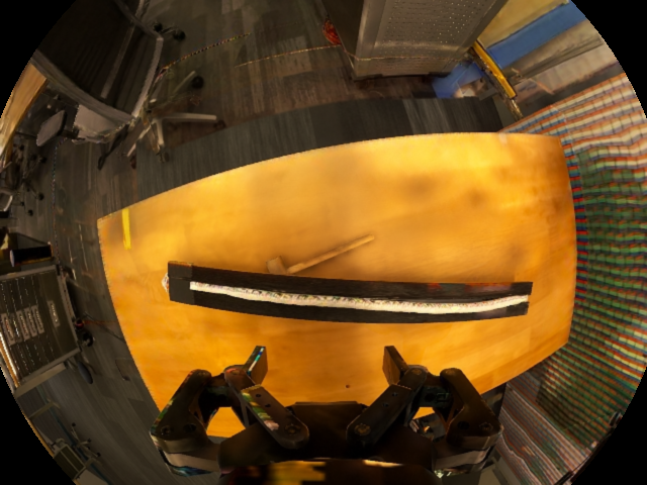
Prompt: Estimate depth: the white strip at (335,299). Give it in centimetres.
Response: 33.0 centimeters

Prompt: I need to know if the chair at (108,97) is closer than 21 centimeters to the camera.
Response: no

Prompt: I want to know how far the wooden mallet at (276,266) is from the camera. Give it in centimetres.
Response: 36.7 centimeters

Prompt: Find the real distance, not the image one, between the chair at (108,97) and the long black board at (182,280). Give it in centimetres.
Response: 84.3 centimeters

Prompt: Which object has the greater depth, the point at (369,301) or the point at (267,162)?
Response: the point at (267,162)

